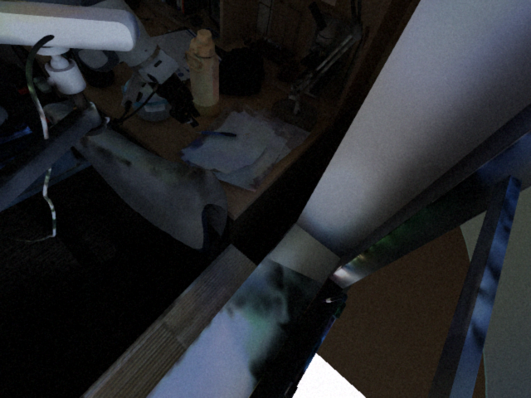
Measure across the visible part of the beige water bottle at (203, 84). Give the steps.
Real span ≈ 8.9 cm
Endpoints: (190, 84), (218, 84)
Apparent span = 218 - 190 = 28 px
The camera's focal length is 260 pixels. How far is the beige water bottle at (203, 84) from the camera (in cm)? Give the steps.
Distance from the camera = focal length × real span / apparent span = 260 × 8.9 / 28 = 82.6 cm
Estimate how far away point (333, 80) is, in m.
1.12
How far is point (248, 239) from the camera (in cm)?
112.9
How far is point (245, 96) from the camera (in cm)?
100.4
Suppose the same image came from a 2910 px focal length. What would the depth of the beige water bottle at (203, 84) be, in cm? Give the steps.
Distance from the camera = focal length × real span / apparent span = 2910 × 8.9 / 28 = 925.0 cm
